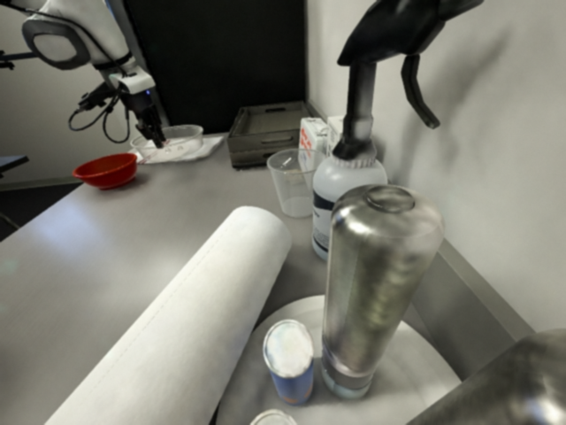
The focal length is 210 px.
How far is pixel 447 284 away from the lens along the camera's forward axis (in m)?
0.211

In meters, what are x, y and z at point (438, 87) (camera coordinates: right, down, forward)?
(0.161, -0.130, 0.220)

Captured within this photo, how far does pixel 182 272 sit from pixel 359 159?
23.4 cm

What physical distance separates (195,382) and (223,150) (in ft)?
2.488

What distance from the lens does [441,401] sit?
8.7cm

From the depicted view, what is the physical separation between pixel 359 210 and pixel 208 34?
3.503 ft

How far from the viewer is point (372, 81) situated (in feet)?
0.704

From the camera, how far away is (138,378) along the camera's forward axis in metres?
0.148

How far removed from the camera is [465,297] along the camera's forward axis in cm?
19.0

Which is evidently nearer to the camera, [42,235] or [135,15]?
[42,235]

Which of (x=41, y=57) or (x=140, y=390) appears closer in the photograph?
(x=140, y=390)

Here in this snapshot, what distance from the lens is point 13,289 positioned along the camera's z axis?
0.356 metres

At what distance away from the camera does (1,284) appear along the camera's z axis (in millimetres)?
366

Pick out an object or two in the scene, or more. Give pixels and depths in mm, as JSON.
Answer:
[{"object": "small blue shaker", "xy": [294, 365], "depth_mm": 158}, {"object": "paper towel roll", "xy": [182, 361], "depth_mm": 161}, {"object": "spray bottle", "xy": [415, 27], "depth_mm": 161}, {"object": "red bowl", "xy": [103, 171], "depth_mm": 678}]

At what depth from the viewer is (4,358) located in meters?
0.268

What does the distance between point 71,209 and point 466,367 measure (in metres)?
0.818

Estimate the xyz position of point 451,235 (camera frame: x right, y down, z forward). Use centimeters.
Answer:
(17.8, 2.4, 22.4)

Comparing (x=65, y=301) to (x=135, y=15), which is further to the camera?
(x=135, y=15)
